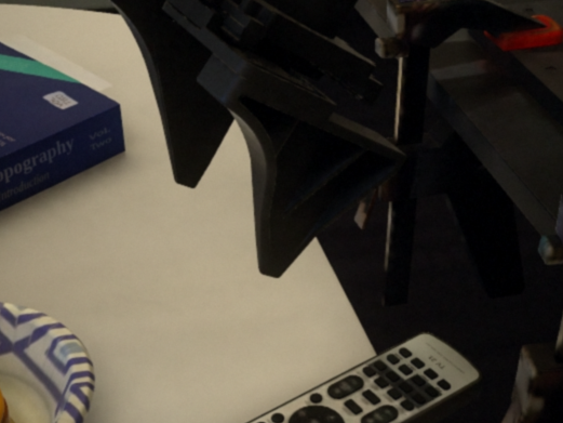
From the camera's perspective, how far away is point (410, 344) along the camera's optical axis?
583 millimetres

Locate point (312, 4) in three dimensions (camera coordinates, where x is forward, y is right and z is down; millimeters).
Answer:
(397, 12, -79)

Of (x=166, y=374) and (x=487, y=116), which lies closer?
(x=487, y=116)

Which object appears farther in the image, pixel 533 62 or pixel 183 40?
pixel 533 62

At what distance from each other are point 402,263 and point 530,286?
1292 mm

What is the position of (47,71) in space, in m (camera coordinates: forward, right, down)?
(0.817, -0.186, -0.110)

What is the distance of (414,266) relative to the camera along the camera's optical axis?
6.352 ft

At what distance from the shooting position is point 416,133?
605 millimetres

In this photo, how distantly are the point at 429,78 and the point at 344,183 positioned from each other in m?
0.176

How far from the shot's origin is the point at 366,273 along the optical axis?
6.295 ft

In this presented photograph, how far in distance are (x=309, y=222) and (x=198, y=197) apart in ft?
1.039

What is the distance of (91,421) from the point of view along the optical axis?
1.841ft

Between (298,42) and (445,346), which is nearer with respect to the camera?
(298,42)

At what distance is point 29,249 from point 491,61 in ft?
1.070

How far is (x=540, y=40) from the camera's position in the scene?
0.583 m

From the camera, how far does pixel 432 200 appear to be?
6.974 feet

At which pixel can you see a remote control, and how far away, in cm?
(410, 390), 55.2 cm

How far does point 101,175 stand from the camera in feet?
2.536
